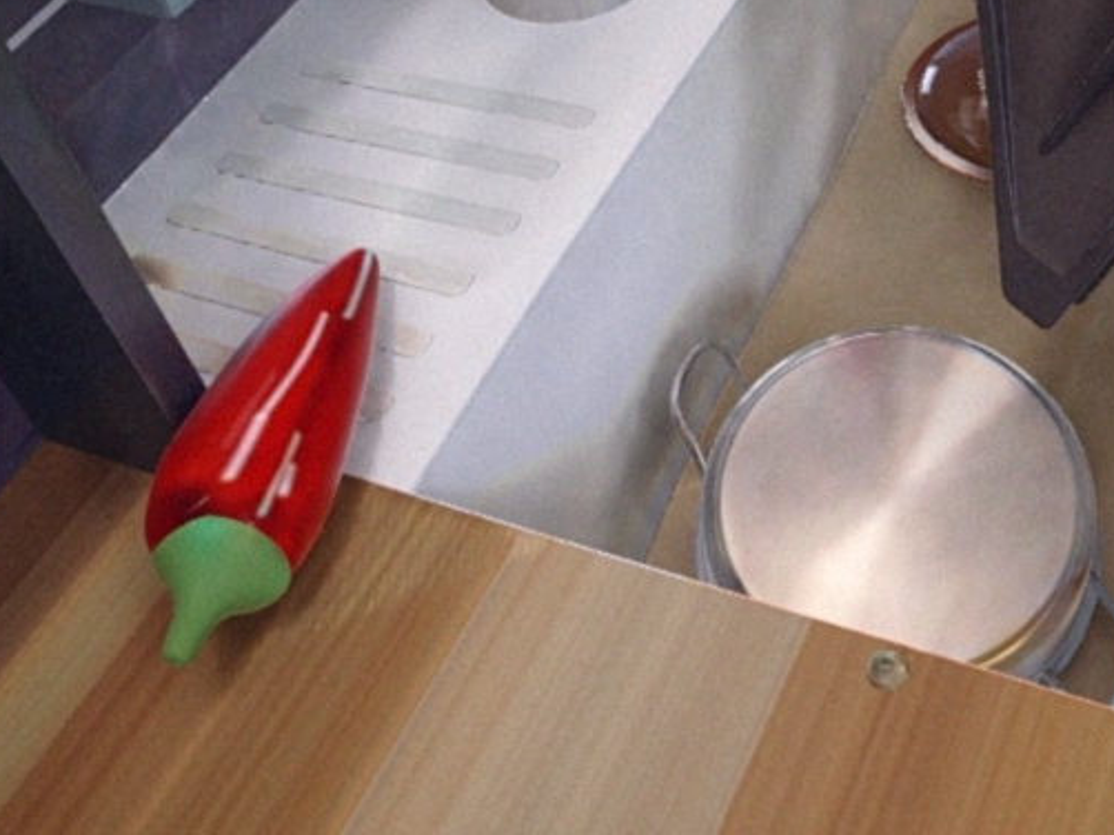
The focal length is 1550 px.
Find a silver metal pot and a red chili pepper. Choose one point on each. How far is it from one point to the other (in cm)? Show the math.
Silver metal pot: pixel (873, 494), depth ~ 35.1 cm
Red chili pepper: pixel (260, 409), depth ~ 28.0 cm
Gap across the image ~ 11.9 cm
Depth gap = 35.1 - 28.0 = 7.1 cm
Distance = sqrt(gap across the image**2 + depth gap**2) = sqrt(11.9**2 + 7.1**2) = 13.9 cm
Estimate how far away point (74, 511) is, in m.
0.305
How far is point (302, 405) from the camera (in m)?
0.285
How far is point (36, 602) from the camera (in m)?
0.292
